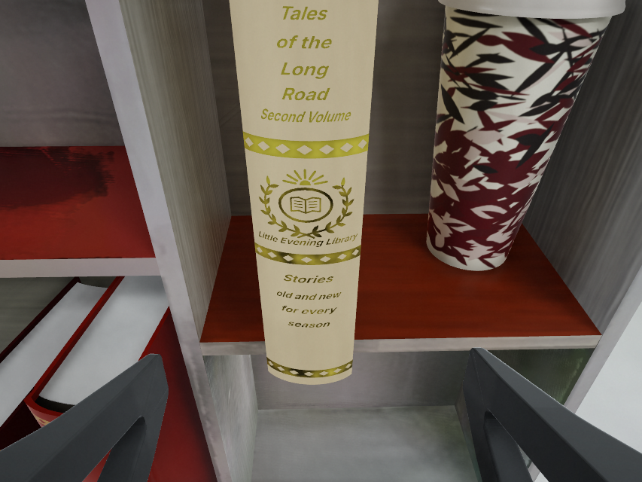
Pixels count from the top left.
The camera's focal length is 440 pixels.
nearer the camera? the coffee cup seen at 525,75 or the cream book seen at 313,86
The cream book.
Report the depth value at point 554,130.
~25.0 cm.
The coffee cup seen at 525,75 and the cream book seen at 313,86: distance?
~13.9 cm.
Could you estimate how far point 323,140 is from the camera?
~15.5 cm.
